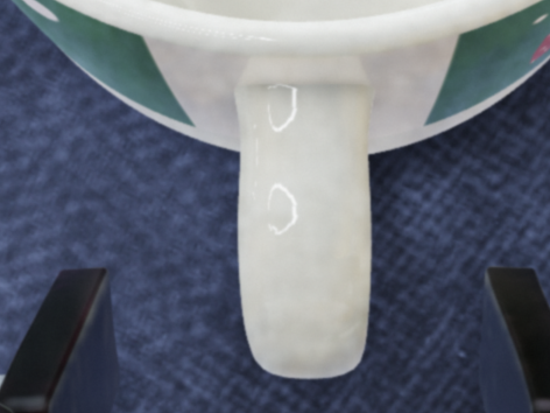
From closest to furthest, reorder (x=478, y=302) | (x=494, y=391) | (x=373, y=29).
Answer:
(x=373, y=29) → (x=494, y=391) → (x=478, y=302)

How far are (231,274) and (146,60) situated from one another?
80mm

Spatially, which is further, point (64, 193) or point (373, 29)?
point (64, 193)

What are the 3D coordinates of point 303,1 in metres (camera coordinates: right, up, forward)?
(0.006, 0.041, 0.199)

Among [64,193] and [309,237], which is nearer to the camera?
[309,237]

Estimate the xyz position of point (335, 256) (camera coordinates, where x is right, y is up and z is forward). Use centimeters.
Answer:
(0.7, -0.6, 12.1)

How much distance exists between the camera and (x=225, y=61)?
0.380ft

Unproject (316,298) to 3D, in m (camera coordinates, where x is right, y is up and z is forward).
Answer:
(0.005, -0.012, 0.123)

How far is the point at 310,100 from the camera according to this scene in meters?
0.122

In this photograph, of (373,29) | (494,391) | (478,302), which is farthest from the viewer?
(478,302)

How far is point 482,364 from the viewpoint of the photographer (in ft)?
0.485

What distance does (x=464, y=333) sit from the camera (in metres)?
0.192

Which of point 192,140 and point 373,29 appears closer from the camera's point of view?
point 373,29

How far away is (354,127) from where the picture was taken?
0.401ft

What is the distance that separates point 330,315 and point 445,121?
0.156 ft

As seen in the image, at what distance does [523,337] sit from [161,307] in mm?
90

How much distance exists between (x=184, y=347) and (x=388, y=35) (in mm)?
101

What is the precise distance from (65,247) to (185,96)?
0.247 ft

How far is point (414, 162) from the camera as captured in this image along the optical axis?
199 millimetres

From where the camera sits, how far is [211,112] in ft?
0.462

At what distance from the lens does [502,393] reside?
0.131 meters

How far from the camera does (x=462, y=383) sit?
190 millimetres

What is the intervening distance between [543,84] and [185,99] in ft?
0.307
